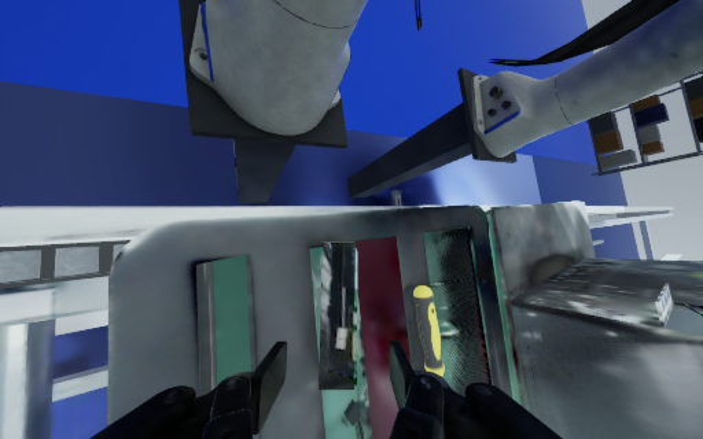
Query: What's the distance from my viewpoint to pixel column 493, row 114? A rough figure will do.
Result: 49 cm.
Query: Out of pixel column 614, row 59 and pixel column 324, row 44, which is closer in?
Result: Pixel column 324, row 44.
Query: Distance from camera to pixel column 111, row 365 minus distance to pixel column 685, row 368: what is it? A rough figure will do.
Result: -8 cm.
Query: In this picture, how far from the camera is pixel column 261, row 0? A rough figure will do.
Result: 14 cm.
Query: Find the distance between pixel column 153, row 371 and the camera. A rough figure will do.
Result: 12 cm.
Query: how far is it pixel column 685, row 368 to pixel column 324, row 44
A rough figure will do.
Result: 45 cm.
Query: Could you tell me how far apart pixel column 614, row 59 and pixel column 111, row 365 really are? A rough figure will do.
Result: 70 cm.
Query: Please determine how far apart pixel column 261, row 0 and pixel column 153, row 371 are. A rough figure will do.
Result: 25 cm.
